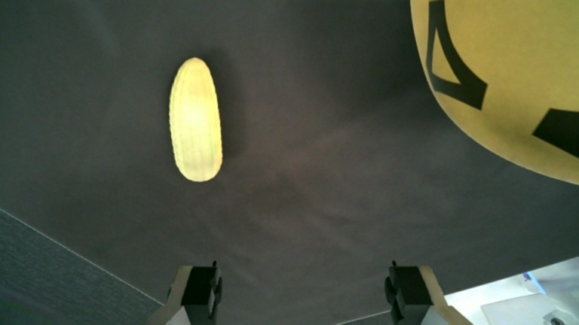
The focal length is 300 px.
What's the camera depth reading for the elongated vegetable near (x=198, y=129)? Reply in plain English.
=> About 0.185 m.
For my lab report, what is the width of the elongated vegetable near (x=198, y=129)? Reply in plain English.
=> I'd put it at 0.031 m.
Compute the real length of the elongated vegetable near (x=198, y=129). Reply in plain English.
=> Looks like 0.081 m.
